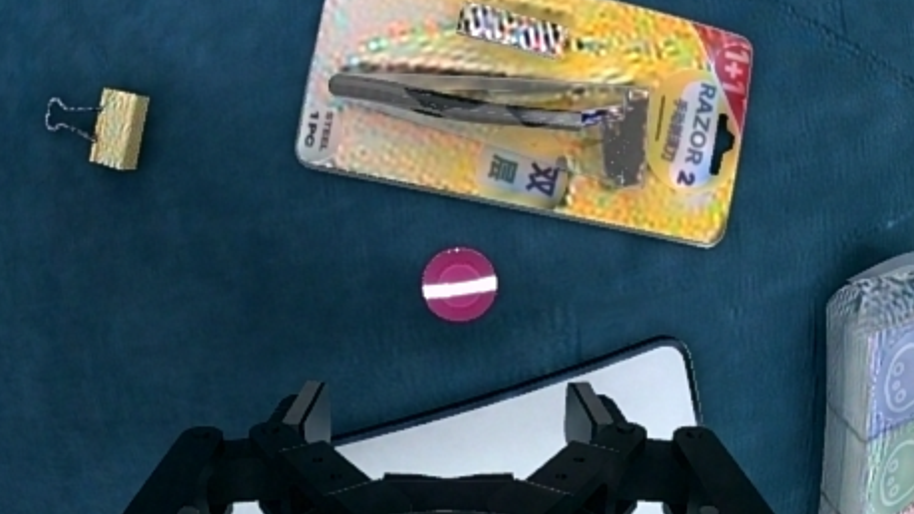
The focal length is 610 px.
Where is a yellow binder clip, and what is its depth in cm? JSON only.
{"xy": [114, 124], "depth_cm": 22.9}
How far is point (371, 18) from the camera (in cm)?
23.5
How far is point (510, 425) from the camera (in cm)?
24.8
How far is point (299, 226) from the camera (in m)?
0.246
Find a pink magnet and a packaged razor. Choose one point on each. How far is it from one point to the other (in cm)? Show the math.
Pink magnet: pixel (472, 279), depth ≈ 24.2 cm
Packaged razor: pixel (407, 40), depth ≈ 23.6 cm
Difference across the image ≈ 9.9 cm
Depth difference = 24.2 − 23.6 = 0.6 cm
Total distance = √(difference across the image² + depth difference²) = √(9.9² + 0.6²) = 9.9 cm
